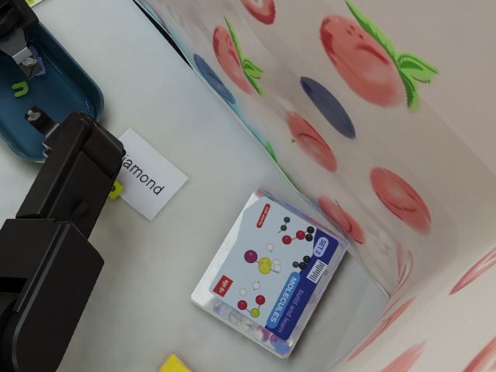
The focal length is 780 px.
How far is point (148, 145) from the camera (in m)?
1.22
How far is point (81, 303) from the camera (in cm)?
84.3
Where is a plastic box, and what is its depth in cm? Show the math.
Location: (256, 263)
Opposite edges: (237, 330), (306, 214)
Size in the image = sqrt((306 - 237)^2 + (330 - 214)^2) = 135 px
True size: about 19.5 cm
Depth = focal length * true size / size in the image = 780 * 19.5 / 135 = 112.7 cm
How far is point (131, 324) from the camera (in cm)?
112.2
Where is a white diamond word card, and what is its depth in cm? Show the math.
Location: (143, 185)
Opposite edges: (121, 196), (158, 152)
Size in the image = sqrt((158 - 121)^2 + (196 - 152)^2) = 57 px
True size: about 9.0 cm
Depth = focal length * true size / size in the image = 780 * 9.0 / 57 = 123.2 cm
